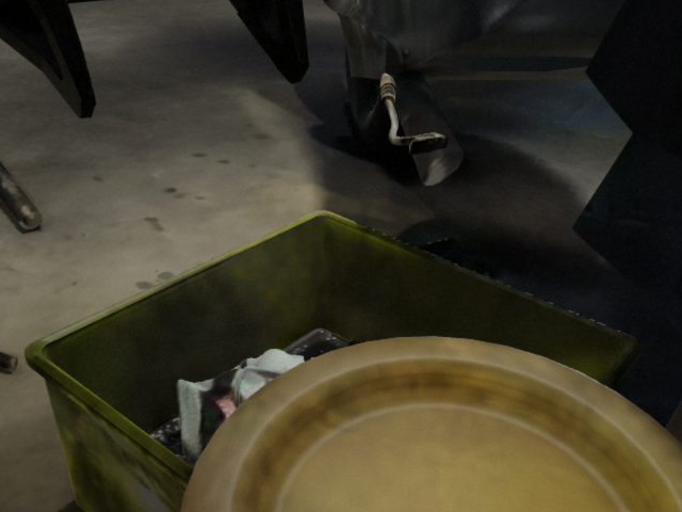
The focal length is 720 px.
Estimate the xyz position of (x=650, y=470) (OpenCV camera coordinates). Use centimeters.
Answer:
(2.7, 1.8, 6.2)

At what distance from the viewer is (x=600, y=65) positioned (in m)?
0.327

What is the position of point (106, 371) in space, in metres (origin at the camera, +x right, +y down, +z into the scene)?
(-0.201, 0.099, 0.616)

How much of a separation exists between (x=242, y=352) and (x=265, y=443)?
698mm

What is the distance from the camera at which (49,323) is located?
0.856m

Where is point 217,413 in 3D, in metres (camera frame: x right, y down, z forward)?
(-0.099, 0.126, 0.576)

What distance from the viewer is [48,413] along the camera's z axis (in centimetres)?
72.0

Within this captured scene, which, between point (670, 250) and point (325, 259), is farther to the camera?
point (325, 259)

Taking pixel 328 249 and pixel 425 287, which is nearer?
pixel 425 287

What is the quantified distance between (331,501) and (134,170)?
1285mm

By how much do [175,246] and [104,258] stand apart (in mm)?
99

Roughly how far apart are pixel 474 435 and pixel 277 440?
1.9 cm

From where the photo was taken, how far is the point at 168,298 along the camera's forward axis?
2.132ft

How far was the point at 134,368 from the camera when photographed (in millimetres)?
640

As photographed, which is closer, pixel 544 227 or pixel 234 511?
pixel 234 511

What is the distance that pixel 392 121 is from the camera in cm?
51.1

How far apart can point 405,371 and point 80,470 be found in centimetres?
58.1

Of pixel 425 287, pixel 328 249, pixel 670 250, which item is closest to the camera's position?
pixel 670 250

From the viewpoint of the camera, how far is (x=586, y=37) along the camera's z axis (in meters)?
0.447

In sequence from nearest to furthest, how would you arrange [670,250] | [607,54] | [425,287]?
[607,54], [670,250], [425,287]

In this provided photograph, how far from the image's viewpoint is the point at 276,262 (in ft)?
2.481

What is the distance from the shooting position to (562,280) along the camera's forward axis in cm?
101.0

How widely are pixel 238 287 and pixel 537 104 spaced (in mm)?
1258
